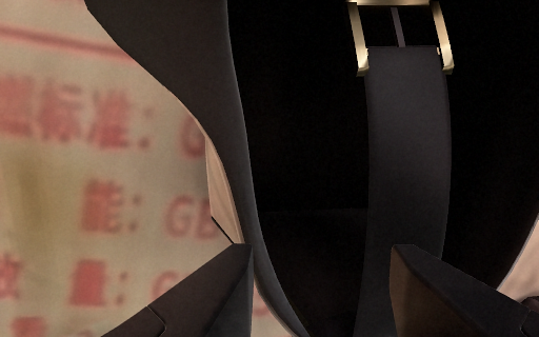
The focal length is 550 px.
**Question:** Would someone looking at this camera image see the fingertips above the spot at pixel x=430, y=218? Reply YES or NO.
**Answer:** NO

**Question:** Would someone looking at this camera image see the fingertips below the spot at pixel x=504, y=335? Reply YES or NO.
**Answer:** NO

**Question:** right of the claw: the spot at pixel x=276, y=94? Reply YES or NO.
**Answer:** NO

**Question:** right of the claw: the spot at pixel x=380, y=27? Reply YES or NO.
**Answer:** YES

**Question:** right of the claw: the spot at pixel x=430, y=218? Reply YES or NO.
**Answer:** YES

